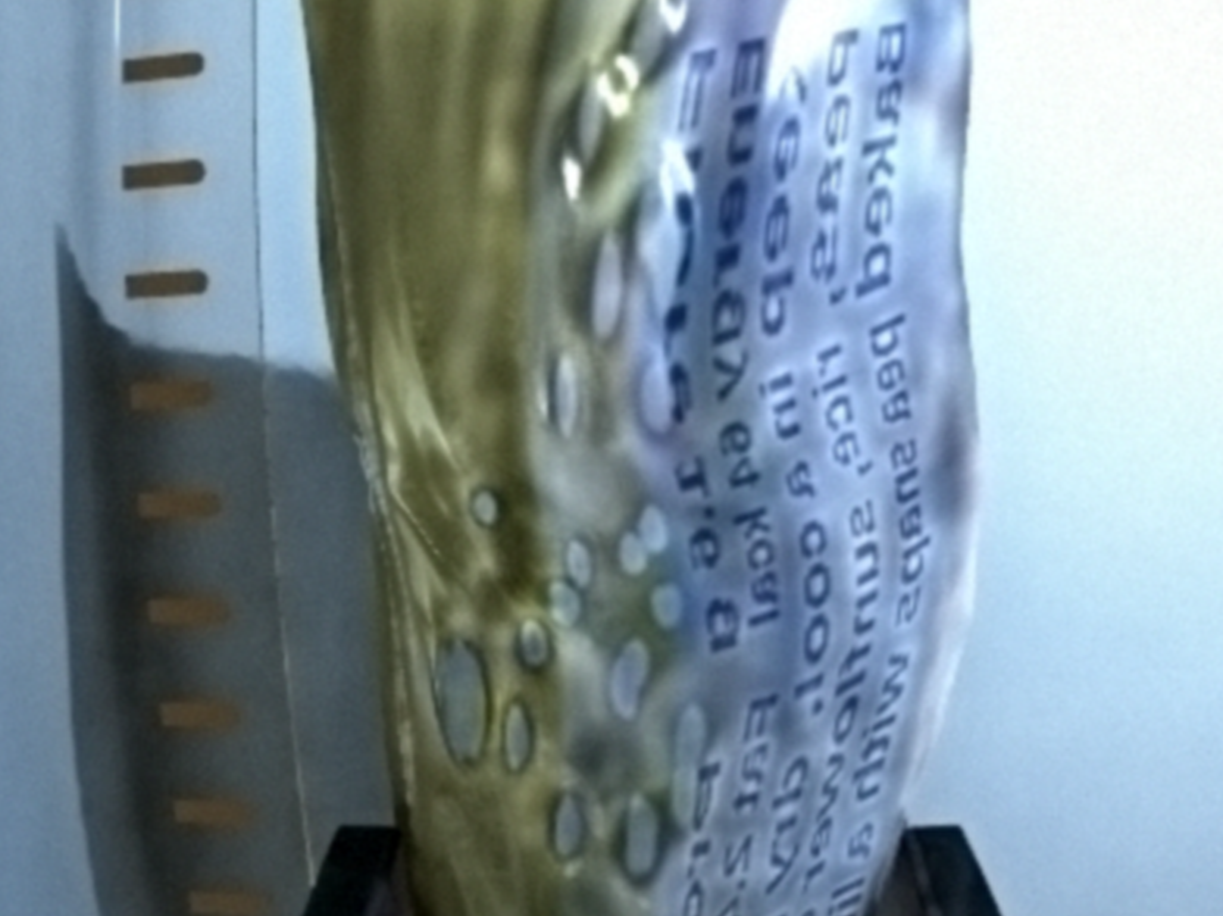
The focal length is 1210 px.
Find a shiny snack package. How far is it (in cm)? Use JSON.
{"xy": [602, 873], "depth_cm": 9.6}
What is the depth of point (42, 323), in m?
0.142
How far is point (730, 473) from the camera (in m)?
0.098
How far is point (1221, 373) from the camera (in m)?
0.162
